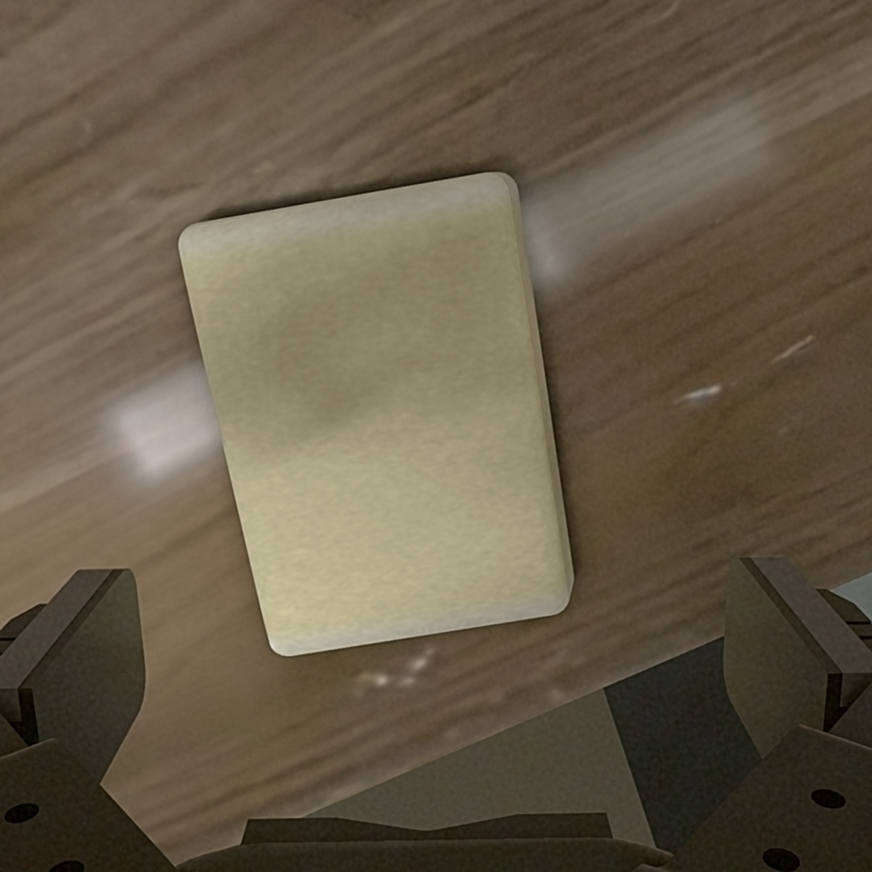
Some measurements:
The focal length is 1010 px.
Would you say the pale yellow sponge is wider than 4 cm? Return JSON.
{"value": true}

